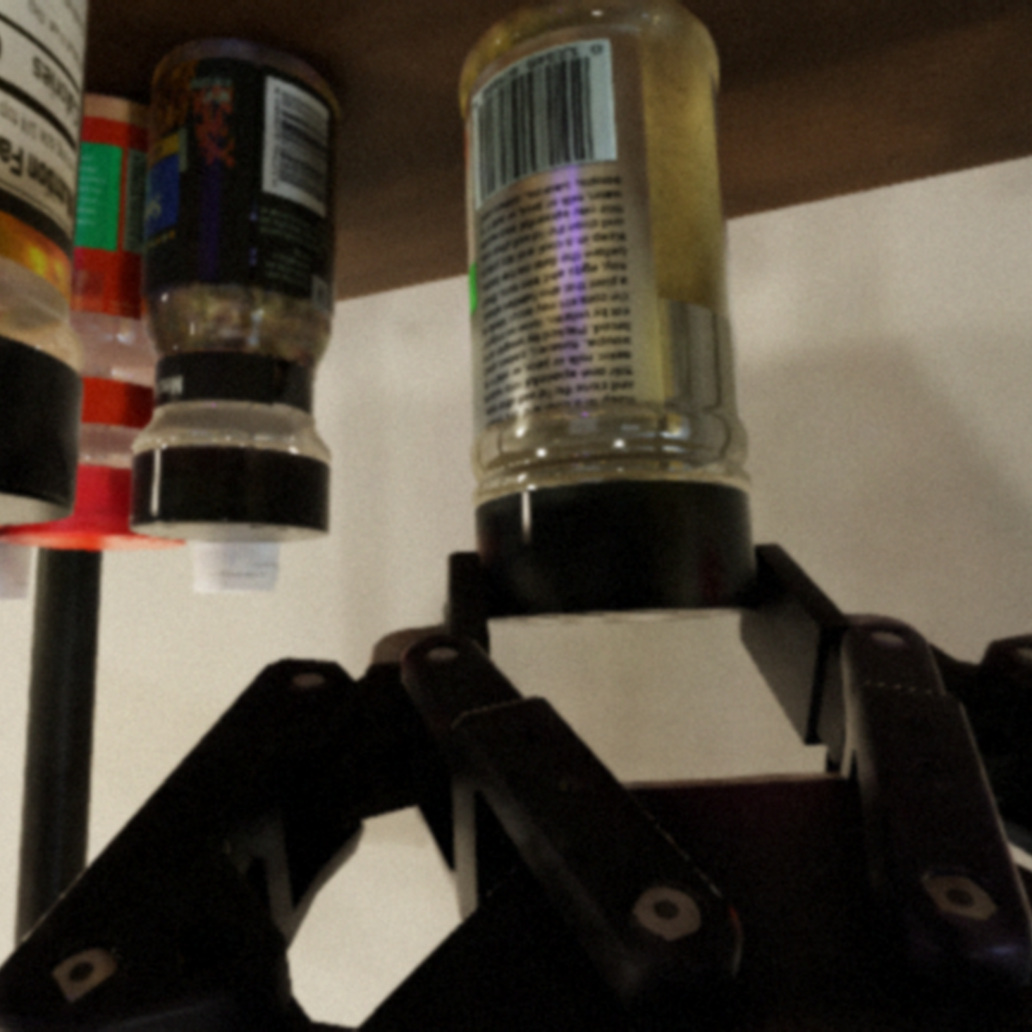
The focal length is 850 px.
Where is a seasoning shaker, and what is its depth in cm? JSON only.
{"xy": [598, 175], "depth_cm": 15.2}
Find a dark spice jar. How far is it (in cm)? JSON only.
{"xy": [249, 304], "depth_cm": 21.7}
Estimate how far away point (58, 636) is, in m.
0.404
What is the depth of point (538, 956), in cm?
7.5
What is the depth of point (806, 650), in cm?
13.8
